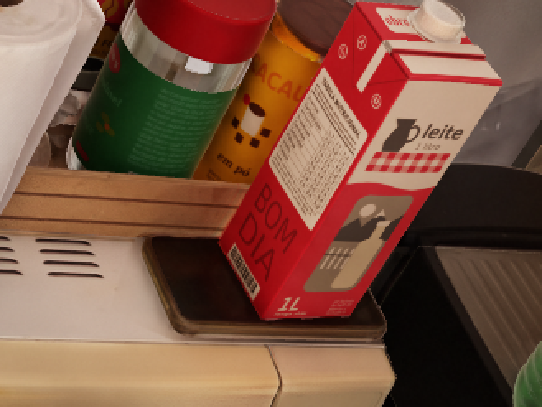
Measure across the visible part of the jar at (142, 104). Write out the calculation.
Actual size ≈ 8.2 cm
Edge pixels: (95, 81), (212, 139)
Size in the image = √((212 − 95)² + (139 − 81)²) = 131 px
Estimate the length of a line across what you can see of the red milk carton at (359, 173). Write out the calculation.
Actual size ≈ 9.5 cm
Edge pixels: (283, 129), (420, 208)
Size in the image = √((420 − 283)² + (208 − 129)²) = 158 px
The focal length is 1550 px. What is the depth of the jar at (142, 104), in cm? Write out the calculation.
Depth = focal length × actual size / size in the image = 1550 × 8.2 / 131 = 97.0 cm
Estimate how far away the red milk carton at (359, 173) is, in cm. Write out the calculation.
Depth = focal length × actual size / size in the image = 1550 × 9.5 / 158 = 93.2 cm
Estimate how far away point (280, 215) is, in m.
0.946
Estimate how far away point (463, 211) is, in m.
1.164
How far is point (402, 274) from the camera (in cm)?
113.4
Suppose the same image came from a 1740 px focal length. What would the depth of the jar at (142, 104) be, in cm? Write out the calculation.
Depth = focal length × actual size / size in the image = 1740 × 8.2 / 131 = 108.9 cm
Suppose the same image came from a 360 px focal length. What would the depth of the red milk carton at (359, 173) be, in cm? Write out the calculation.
Depth = focal length × actual size / size in the image = 360 × 9.5 / 158 = 21.6 cm
